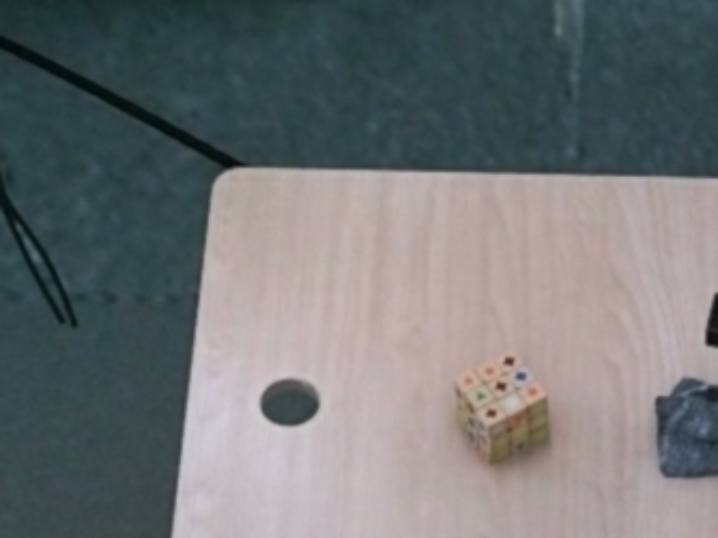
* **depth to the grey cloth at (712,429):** 3.13m
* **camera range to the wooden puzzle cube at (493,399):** 3.13m
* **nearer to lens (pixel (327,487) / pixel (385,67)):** pixel (327,487)
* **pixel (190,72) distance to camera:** 4.35m
